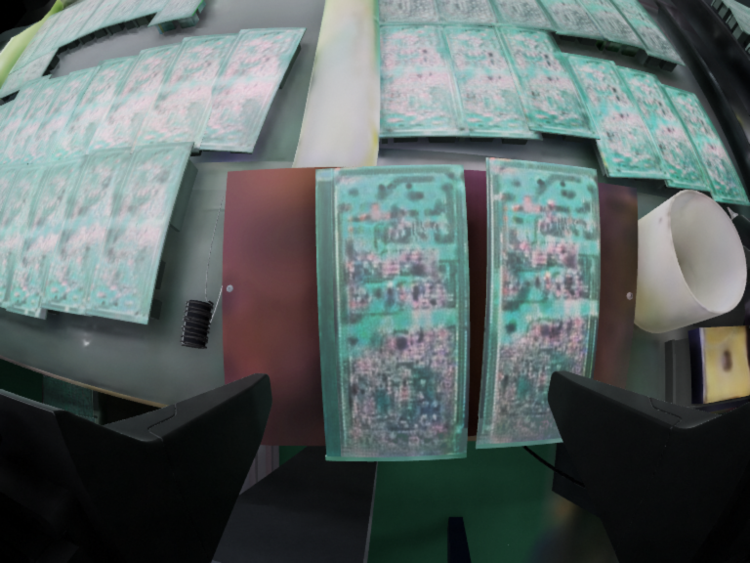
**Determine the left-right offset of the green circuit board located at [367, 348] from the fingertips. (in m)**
0.017 metres to the left

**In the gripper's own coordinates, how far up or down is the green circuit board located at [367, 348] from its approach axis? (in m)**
0.010 metres down

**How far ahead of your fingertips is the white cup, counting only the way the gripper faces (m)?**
0.110 metres

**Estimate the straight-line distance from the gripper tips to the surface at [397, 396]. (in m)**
0.067 metres

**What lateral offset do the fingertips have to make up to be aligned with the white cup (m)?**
0.222 metres to the right

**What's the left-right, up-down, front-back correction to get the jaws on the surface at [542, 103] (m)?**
0.115 metres to the right, 0.141 metres up, 0.180 metres forward

